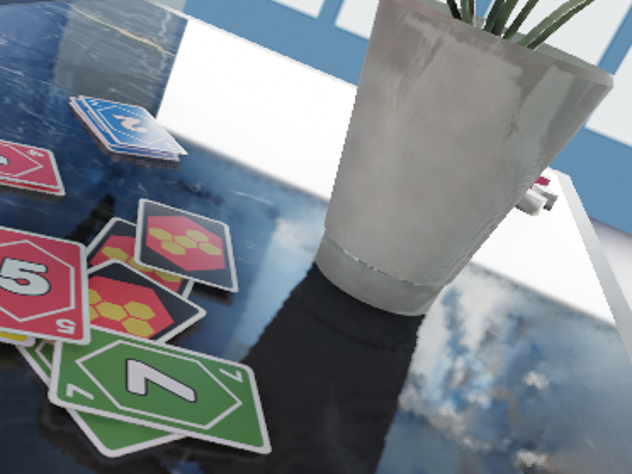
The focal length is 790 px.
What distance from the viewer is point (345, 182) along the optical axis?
0.455 m

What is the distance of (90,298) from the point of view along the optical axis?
33.9cm

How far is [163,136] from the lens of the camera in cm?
57.2

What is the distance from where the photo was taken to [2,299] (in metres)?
0.302

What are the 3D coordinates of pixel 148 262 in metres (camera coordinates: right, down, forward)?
(-0.084, 0.013, 0.391)

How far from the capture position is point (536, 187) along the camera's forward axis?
85.6 centimetres

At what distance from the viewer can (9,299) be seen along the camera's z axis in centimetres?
30.4

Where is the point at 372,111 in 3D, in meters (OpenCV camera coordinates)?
(0.028, -0.066, 0.431)

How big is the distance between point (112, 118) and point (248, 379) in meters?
0.299

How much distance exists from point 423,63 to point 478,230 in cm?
9.7

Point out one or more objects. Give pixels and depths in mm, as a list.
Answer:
- red card (0, 274): 318 mm
- green card (231, 418): 303 mm

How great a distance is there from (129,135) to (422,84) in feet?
0.752

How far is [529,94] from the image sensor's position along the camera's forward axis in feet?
1.300

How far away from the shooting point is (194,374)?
31.8cm

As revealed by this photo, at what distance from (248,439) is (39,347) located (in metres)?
0.088
